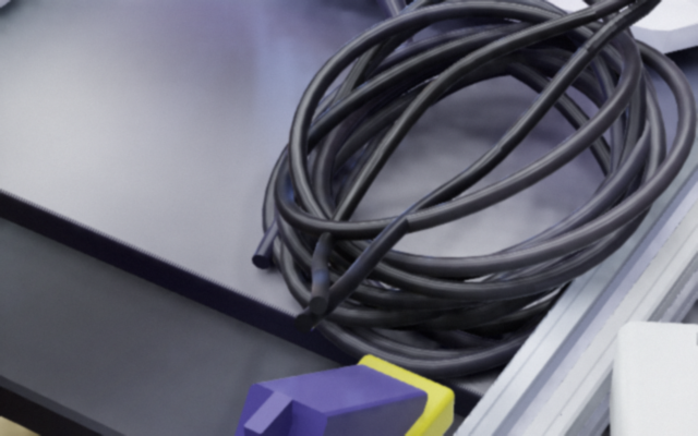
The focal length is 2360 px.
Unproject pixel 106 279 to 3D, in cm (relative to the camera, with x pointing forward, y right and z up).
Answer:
(73.0, -7.5, -1.9)

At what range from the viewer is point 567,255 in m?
0.674

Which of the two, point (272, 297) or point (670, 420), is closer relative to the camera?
point (670, 420)

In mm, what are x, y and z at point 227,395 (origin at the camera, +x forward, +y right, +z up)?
(692, -36, -52)

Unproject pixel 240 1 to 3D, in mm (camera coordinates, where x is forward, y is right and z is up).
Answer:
(825, -38, 76)

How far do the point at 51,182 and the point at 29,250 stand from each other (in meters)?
0.023

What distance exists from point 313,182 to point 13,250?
102 mm

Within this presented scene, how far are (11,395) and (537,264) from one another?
0.529 ft

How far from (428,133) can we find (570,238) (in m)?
0.120

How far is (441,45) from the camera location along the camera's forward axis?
0.739 meters

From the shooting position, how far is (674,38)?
2.567ft

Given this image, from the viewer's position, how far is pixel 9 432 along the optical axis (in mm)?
1031

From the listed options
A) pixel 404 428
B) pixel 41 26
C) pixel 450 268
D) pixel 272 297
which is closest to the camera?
pixel 404 428

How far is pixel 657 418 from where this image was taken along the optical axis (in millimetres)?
612

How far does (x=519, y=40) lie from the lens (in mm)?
688

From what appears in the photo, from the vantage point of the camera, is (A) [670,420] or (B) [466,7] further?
(B) [466,7]

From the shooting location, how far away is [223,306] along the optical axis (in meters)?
0.716

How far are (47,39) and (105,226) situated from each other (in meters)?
0.102

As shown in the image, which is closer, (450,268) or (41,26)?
(450,268)

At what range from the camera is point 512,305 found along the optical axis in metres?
0.676

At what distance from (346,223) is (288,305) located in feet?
0.158

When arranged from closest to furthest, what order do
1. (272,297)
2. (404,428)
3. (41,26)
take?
(404,428), (272,297), (41,26)

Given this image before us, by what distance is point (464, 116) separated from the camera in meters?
0.776
